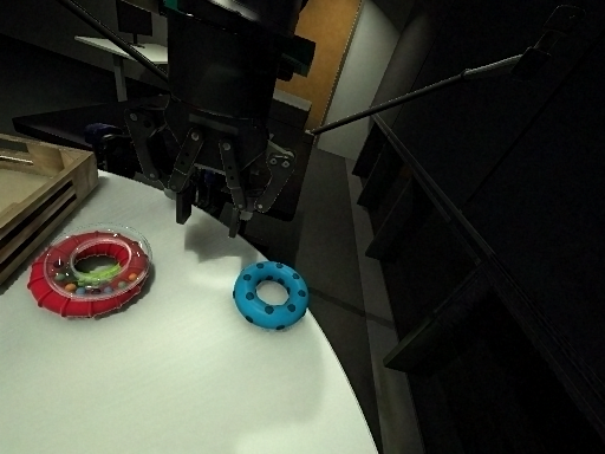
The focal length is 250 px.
1. Judge whether the blue ring seen at (292, 312) lies more than 20 inches away from the camera. Yes or no?
No
2. What's the straight distance from the blue ring seen at (292, 312) over to the clear ring seen at (82, 285), in inches? Digits only.
7.9
3. Work out how far the clear ring seen at (82, 285) is from the camera's viewpoint. In inches, please. Digits only.
8.5
4. Check the photo: how much farther is the surface at (59, 234) than the surface at (333, 443), in inches? Digits only.
3.0
